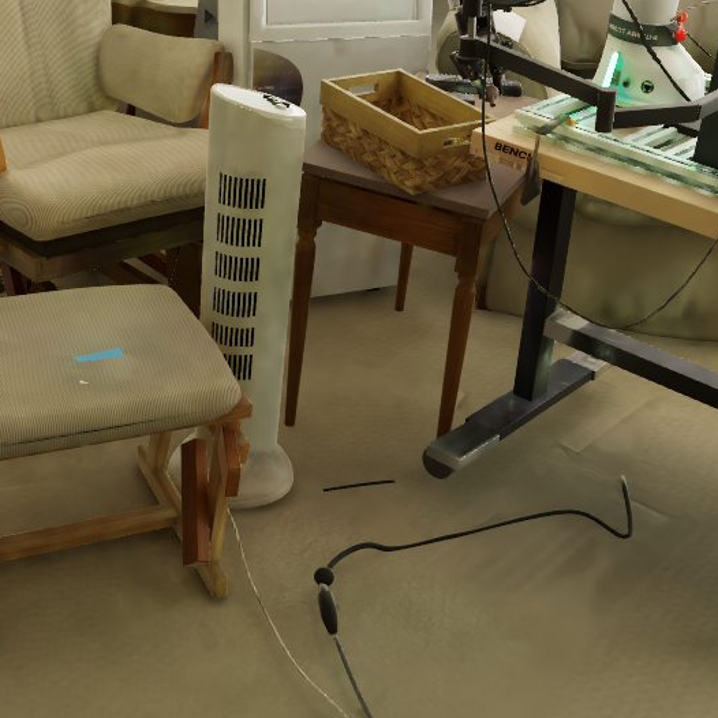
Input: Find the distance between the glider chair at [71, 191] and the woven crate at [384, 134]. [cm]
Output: 60 cm
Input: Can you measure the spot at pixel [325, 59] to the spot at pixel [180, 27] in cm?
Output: 61 cm
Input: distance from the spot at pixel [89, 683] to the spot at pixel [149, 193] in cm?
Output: 98 cm
